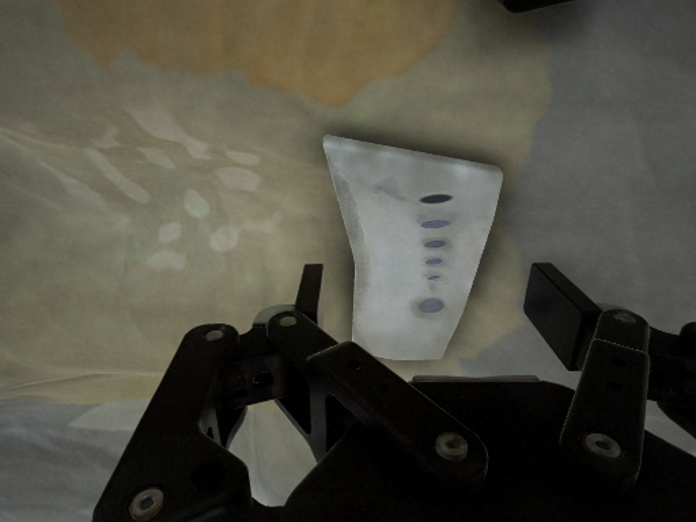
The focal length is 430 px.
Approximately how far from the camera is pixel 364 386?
0.280 feet

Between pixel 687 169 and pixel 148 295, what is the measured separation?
0.244m

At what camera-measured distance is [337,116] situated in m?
0.164

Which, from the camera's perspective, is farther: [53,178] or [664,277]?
[53,178]

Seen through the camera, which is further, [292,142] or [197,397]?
[292,142]

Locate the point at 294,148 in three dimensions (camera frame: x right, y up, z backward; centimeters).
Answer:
(-2.2, 4.5, -17.2)

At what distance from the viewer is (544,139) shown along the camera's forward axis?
0.165 m

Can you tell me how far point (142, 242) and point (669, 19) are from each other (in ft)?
0.819

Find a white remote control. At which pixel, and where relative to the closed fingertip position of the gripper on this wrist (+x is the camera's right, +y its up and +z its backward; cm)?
[403, 204], offset (-0.6, 2.9, -0.3)

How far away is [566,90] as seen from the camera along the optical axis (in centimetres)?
15.9

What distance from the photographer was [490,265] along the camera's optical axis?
0.665 feet

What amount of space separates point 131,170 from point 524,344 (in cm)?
20.5

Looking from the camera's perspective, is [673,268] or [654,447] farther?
[673,268]

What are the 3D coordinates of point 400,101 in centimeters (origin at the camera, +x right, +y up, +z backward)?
(2.0, 6.1, -16.5)

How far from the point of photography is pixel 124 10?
0.432ft

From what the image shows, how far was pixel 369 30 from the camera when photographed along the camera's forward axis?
0.527ft

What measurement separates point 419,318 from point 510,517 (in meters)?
0.149

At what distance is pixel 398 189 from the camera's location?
0.170 metres
